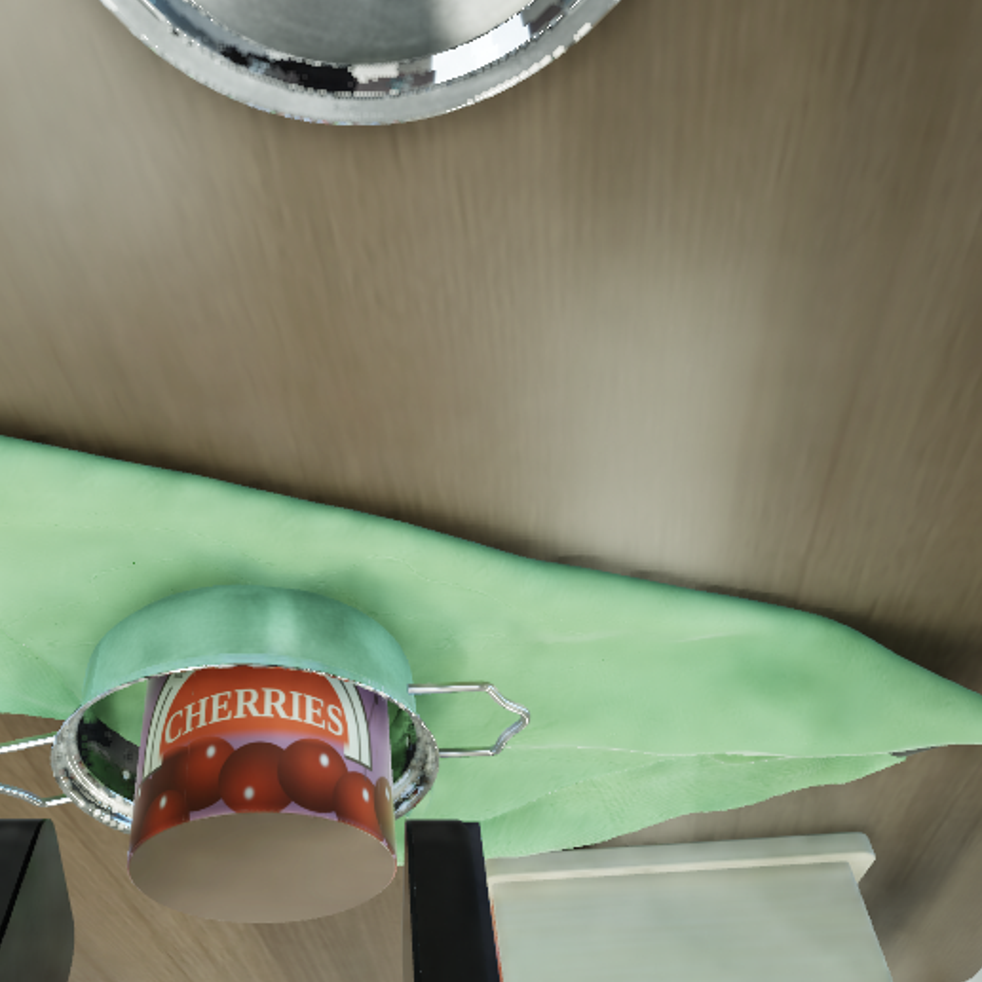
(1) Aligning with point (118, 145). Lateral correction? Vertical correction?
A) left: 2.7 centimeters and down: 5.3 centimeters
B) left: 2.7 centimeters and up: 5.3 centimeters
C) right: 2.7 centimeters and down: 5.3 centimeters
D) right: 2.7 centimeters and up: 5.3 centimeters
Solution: B
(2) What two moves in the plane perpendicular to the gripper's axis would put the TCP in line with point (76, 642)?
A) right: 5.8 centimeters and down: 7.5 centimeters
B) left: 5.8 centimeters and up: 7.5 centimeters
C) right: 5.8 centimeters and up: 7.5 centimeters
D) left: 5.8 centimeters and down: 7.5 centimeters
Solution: D
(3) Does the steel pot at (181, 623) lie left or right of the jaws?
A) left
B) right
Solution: A
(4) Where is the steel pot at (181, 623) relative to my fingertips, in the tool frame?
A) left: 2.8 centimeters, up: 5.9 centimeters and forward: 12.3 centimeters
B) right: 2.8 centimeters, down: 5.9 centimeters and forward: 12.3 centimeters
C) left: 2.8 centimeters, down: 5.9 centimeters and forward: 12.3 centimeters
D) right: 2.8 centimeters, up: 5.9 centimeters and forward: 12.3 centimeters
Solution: C
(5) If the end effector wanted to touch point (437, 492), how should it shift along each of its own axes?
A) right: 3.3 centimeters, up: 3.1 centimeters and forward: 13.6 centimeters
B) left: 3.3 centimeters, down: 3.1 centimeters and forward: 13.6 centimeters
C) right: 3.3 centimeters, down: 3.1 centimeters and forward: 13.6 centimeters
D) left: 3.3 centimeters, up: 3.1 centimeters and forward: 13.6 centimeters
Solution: C
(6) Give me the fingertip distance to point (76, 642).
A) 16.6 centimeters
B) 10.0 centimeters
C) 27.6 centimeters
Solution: A
